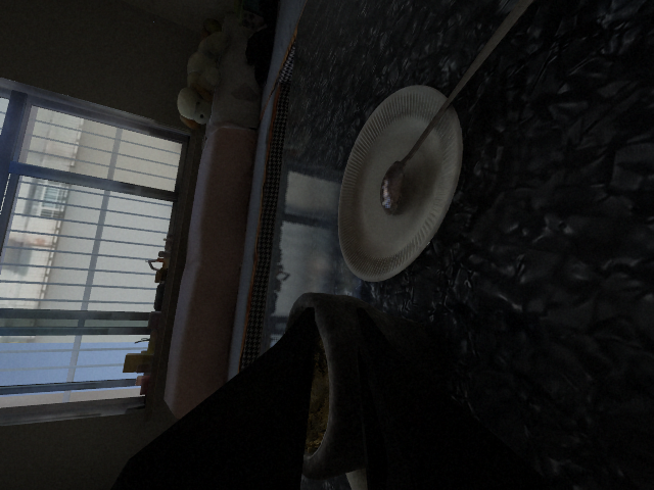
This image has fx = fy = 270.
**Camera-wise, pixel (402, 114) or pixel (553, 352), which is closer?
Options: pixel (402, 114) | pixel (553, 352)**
pixel (553, 352)

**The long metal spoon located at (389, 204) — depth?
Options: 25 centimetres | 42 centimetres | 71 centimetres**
25 centimetres

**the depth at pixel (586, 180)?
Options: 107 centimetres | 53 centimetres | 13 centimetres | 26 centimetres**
13 centimetres

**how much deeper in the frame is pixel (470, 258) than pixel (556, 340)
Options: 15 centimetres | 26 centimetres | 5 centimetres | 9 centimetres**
5 centimetres

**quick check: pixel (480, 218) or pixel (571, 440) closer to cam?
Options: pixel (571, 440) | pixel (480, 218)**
pixel (571, 440)

